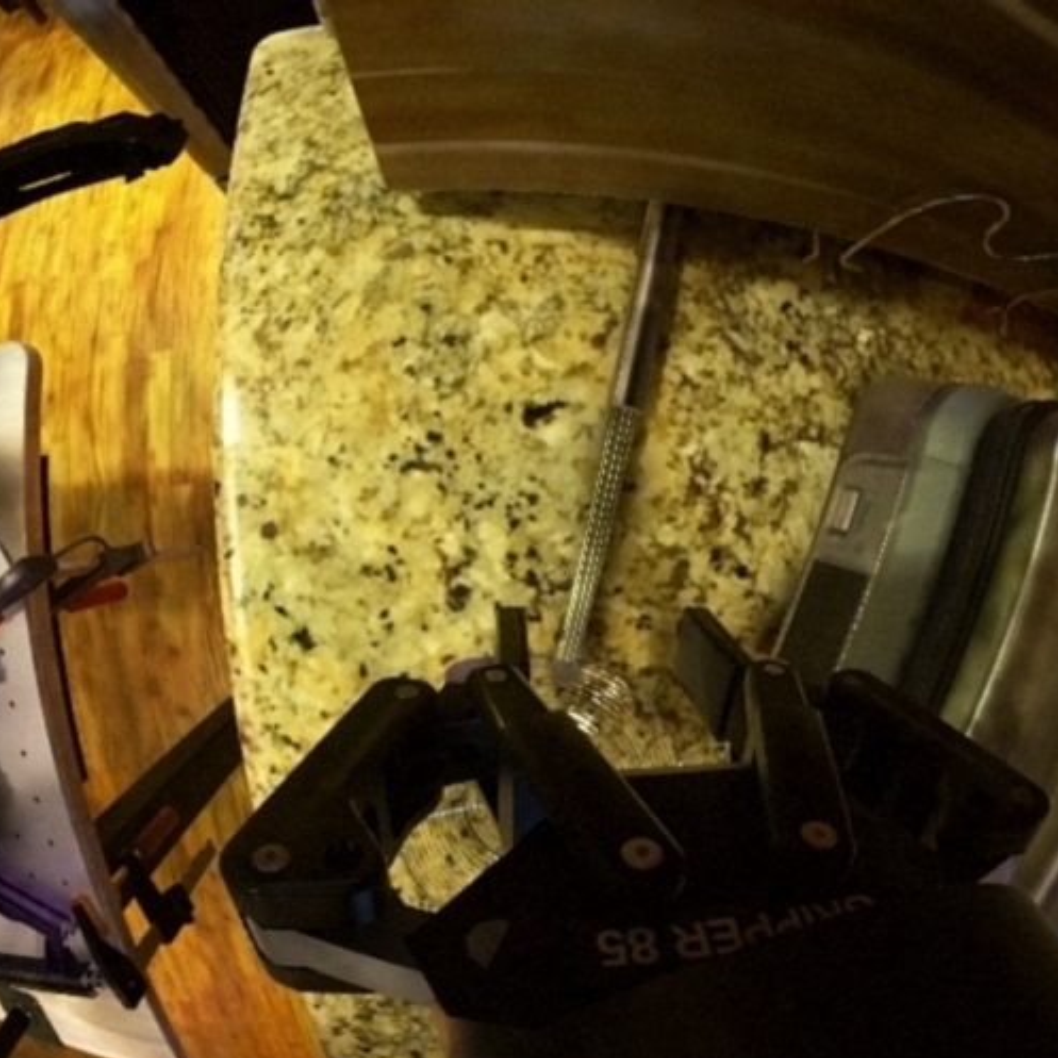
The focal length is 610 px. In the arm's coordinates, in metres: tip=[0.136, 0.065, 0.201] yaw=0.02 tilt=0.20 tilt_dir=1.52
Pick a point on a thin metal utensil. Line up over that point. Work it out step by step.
Thin metal utensil: pixel (648, 275)
Where the gripper would land: (551, 575)
Error right in the image ≈ 0.041 m
Error up in the image ≈ 0.144 m
Image right, in the arm's axes = (cos(yaw), sin(yaw)) = (cos(0.02), sin(0.02)) = (1.000, 0.020)
Image up, in the arm's axes = (-sin(yaw), cos(yaw)) = (-0.020, 1.000)
Move = error right · image right + error up · image up = 0.041 · (1.000, 0.020) + 0.144 · (-0.020, 1.000) = (0.038, 0.145) m
Goal = tip + move = (0.136, 0.065) + (0.038, 0.145) = (0.174, 0.210) m
Distance to move = √(0.038² + 0.145²) = 0.150 m
Lined up already (within 0.02 m)? 0.150 ≥ 0.02, so no
